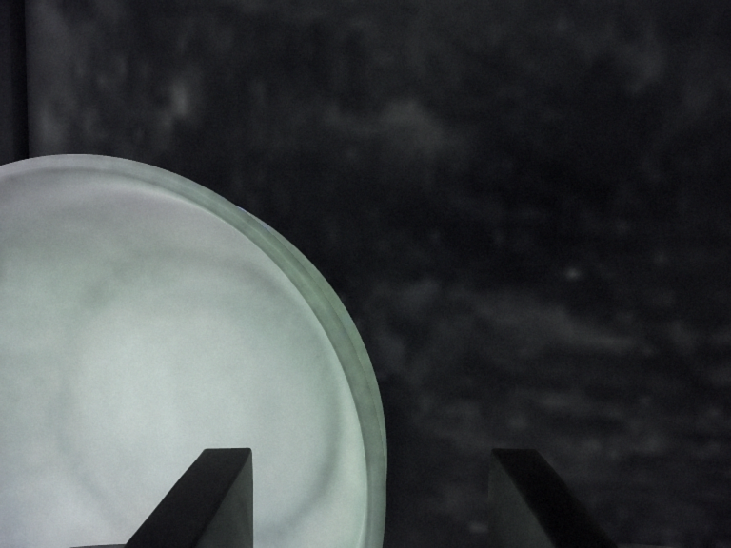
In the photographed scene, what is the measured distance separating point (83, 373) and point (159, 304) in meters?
0.028

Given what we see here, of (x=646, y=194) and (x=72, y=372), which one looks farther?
(x=72, y=372)

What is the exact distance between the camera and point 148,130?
0.180 metres

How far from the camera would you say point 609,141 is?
156 mm

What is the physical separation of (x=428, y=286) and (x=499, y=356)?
0.022 m

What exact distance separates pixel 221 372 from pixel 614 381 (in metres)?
0.092

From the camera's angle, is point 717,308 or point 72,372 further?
point 72,372

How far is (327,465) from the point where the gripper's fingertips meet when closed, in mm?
68

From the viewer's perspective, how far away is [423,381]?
16.9cm

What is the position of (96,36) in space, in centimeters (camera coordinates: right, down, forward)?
(-6.7, -5.9, 18.1)

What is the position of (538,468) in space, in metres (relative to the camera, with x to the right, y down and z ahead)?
(0.022, 0.025, 0.094)

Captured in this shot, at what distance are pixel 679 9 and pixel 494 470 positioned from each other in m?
0.107

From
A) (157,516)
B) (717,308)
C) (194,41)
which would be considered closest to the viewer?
(157,516)

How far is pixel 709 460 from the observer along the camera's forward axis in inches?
6.15

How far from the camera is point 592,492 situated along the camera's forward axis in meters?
0.162

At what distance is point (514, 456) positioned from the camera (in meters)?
0.099

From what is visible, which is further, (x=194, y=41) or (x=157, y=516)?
(x=194, y=41)

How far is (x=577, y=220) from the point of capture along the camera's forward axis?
158 millimetres

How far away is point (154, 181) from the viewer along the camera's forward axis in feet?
0.405

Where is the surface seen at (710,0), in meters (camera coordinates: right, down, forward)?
(0.071, -0.056, 0.149)

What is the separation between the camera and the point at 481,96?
0.161m

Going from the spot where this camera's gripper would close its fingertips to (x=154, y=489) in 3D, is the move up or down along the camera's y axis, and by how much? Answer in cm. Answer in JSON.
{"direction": "down", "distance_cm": 2.0}

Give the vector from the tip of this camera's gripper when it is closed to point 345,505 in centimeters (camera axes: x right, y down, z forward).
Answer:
(-0.5, 1.6, 5.3)

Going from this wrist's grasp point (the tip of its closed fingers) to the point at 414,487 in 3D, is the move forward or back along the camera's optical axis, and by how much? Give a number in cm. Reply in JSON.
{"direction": "forward", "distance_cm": 6.6}

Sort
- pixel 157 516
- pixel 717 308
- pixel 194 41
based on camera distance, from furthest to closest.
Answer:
pixel 194 41 → pixel 717 308 → pixel 157 516

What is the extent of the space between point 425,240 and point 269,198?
0.039 meters
